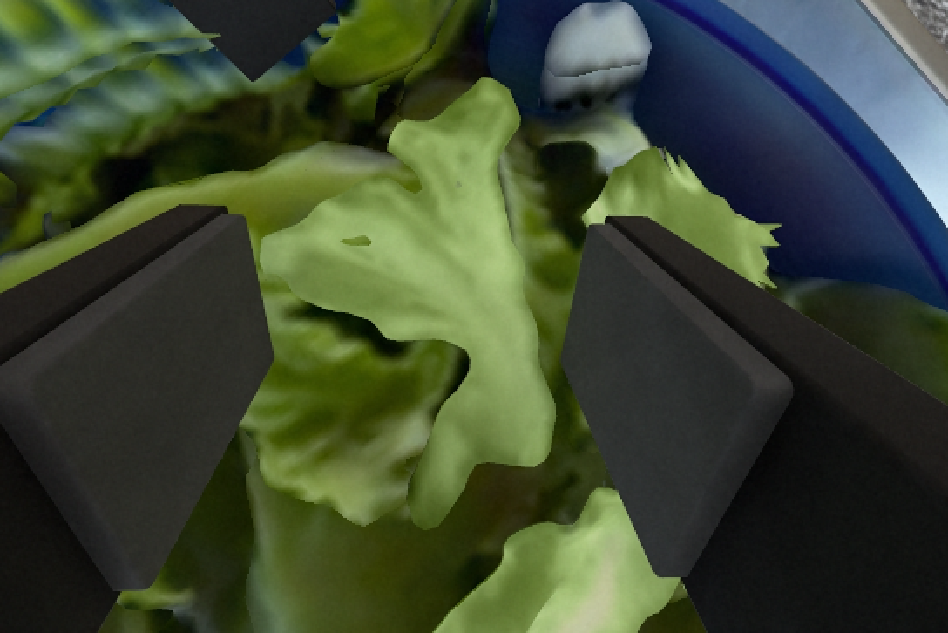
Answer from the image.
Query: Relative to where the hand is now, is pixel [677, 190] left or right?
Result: right
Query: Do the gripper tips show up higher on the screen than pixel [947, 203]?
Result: no
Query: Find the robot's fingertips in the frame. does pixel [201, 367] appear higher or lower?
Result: lower
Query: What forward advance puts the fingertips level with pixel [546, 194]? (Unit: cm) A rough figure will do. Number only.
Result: 3
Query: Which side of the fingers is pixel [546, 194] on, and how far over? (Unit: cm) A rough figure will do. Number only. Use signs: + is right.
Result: 3
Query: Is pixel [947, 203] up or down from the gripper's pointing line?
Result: down
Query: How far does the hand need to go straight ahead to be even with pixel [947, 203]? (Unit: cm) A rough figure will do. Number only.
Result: 13
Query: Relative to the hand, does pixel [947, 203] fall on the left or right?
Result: right
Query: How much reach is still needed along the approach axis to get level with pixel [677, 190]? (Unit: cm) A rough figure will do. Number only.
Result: 3
